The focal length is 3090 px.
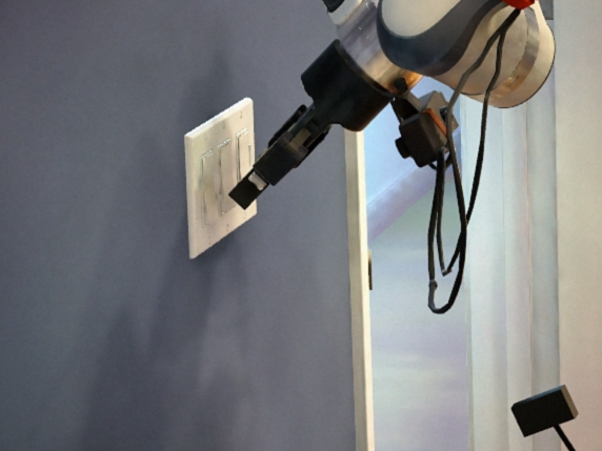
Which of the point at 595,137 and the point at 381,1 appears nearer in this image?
the point at 381,1

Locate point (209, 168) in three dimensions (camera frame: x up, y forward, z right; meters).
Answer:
(0.051, 2.799, -0.082)

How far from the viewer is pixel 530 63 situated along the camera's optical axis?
266.1cm

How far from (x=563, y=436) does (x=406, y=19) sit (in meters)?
0.498

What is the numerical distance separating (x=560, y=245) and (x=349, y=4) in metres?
1.324

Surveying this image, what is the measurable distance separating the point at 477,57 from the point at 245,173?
349 millimetres

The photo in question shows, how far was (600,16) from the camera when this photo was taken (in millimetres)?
3931

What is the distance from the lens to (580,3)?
3936mm

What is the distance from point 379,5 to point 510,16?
0.114 meters

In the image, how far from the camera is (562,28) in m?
3.953

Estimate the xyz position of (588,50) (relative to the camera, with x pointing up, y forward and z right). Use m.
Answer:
(0.223, 3.948, 0.367)

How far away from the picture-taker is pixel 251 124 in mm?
2900

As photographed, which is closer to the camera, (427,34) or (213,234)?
(427,34)

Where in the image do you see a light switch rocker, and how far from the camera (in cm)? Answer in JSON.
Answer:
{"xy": [225, 157], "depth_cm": 283.7}

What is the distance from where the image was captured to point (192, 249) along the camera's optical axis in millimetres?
2783

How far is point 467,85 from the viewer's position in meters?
2.651

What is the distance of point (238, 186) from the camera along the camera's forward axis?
2.820 metres

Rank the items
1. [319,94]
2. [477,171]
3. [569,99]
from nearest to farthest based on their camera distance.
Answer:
[477,171] → [319,94] → [569,99]
